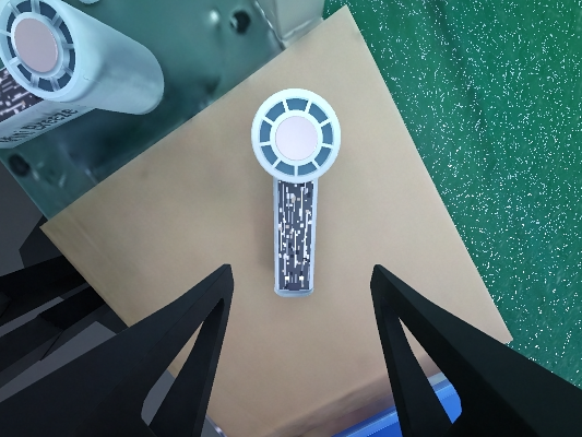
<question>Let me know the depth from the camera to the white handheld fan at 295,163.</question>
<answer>~14 cm.</answer>
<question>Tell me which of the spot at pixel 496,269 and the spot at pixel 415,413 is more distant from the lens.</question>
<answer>The spot at pixel 496,269.</answer>
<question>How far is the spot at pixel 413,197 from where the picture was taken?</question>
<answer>~20 cm.</answer>
